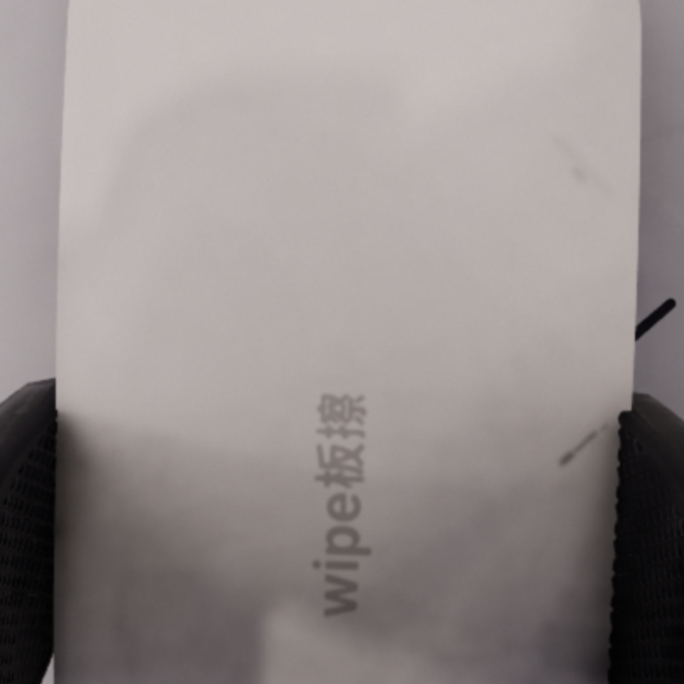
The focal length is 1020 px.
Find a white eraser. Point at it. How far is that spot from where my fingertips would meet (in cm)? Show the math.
Where the fingertips would meet: pixel (338, 454), depth ≈ 11.8 cm
White eraser: pixel (277, 494), depth ≈ 10.4 cm
Ahead = object depth − fingertip depth = 10.4 − 11.8 = -1.4 cm
Right of the fingertips ≈ -0.7 cm
Down from the fingertips ≈ 0.1 cm
Distance = √(ahead² + right² + down²) = √((-1.4)² + (-0.7)² + 0.1²) = 1.6 cm
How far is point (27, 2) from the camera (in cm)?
16.3
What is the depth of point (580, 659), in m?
0.107
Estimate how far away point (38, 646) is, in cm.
10.6
